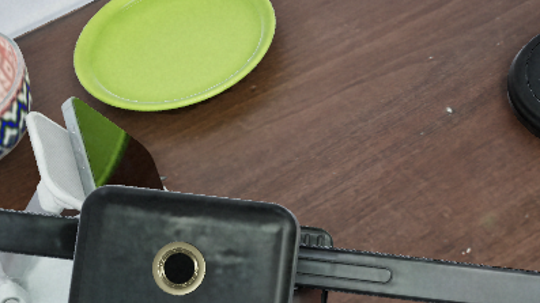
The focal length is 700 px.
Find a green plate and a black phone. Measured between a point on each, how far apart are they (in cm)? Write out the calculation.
Green plate: pixel (187, 26), depth ≈ 54.6 cm
Black phone: pixel (392, 277), depth ≈ 12.1 cm
Offset in the image plane ≈ 21.8 cm
Depth offset = 54.6 − 12.1 = 42.5 cm
Straight-line distance = √(offset in the image plane² + depth offset²) = √(21.8² + 42.5²) = 47.8 cm
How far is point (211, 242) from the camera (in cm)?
11.3
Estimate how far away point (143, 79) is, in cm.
51.4
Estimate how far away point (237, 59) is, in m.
0.512
